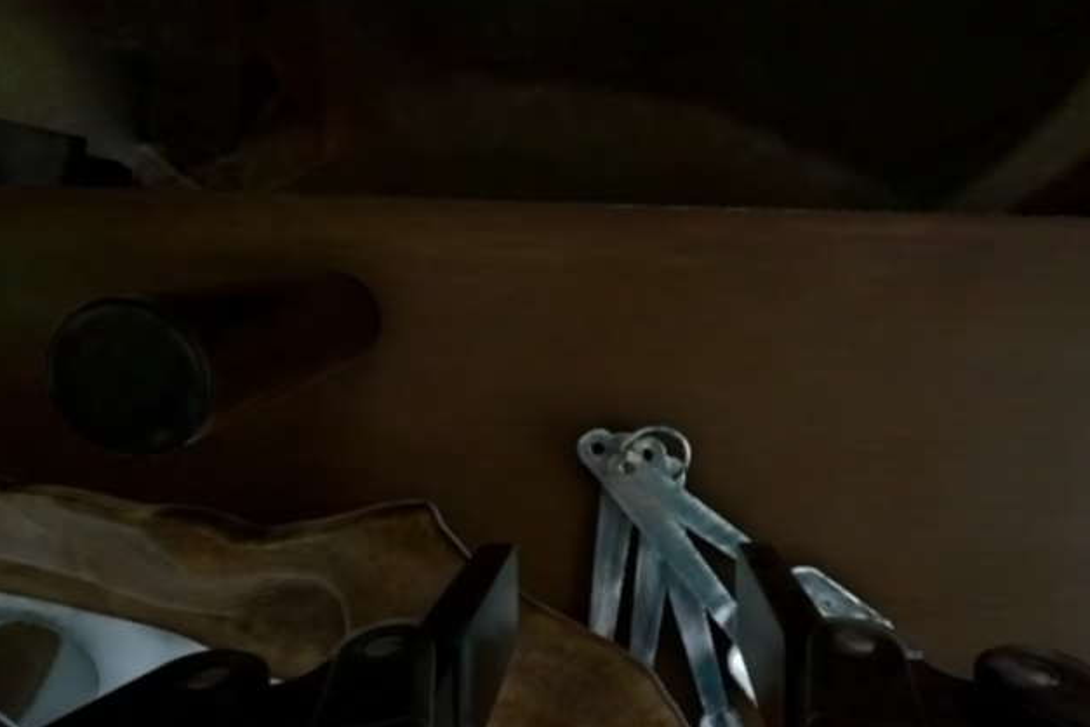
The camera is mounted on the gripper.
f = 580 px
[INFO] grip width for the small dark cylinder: 31 millimetres
